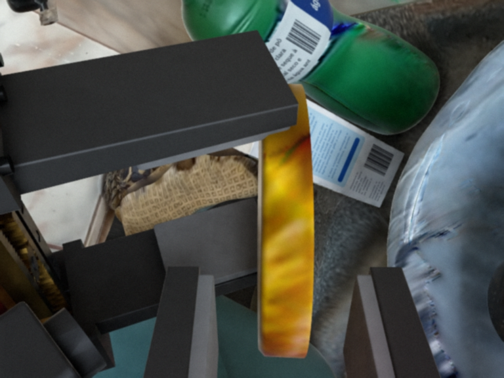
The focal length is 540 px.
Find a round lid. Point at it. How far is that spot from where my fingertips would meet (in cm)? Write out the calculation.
Where the fingertips would meet: pixel (282, 313), depth ≈ 12.0 cm
Round lid: pixel (275, 308), depth ≈ 11.7 cm
Forward = object depth - fingertip depth = 11.7 - 12.0 = -0.3 cm
Right of the fingertips ≈ -0.2 cm
Down from the fingertips ≈ -0.2 cm
Distance = sqrt(forward^2 + right^2 + down^2) = sqrt((-0.3)^2 + (-0.2)^2 + (-0.2)^2) = 0.4 cm
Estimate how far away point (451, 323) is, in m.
0.264
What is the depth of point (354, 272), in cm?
54.1
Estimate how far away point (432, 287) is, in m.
0.272
